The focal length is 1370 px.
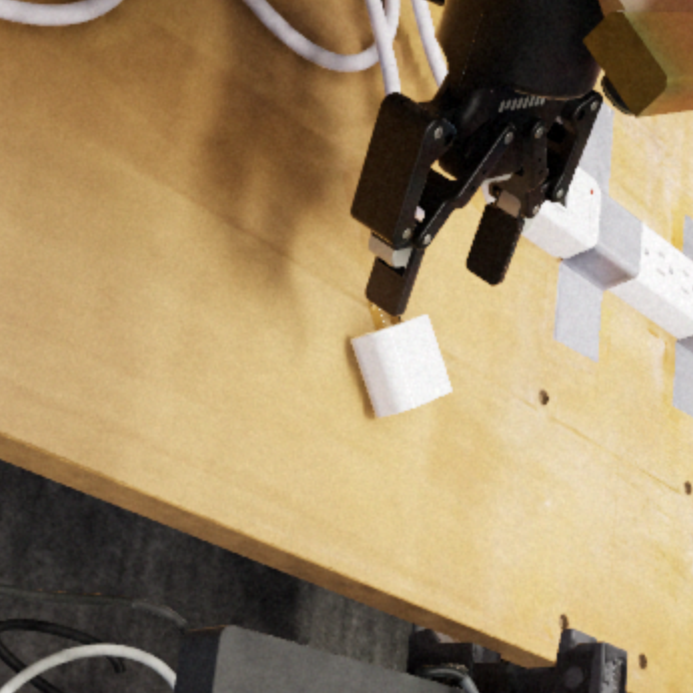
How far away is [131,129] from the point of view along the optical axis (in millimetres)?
629

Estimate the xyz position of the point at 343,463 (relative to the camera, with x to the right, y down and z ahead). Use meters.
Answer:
(-0.001, 0.058, 0.677)

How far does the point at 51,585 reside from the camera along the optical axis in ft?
4.618

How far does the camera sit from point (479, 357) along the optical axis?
0.771 meters

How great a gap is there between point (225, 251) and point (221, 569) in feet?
3.161

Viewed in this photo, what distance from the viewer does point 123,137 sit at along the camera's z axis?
2.051 ft

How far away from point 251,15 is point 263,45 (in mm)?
15

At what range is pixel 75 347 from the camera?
0.582 m

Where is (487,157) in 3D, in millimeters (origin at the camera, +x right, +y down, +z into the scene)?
(62, -83, 607)

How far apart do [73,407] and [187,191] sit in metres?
0.126

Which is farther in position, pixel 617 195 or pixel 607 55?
pixel 617 195

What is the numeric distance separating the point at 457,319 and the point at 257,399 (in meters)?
0.162

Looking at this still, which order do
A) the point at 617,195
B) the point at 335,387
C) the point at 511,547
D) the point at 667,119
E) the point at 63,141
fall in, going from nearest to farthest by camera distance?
the point at 63,141
the point at 335,387
the point at 511,547
the point at 617,195
the point at 667,119

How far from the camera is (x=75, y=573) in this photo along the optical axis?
1.430m

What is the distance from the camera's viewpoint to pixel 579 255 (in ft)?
2.751

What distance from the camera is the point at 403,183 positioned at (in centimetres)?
58.1

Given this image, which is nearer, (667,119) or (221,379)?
(221,379)
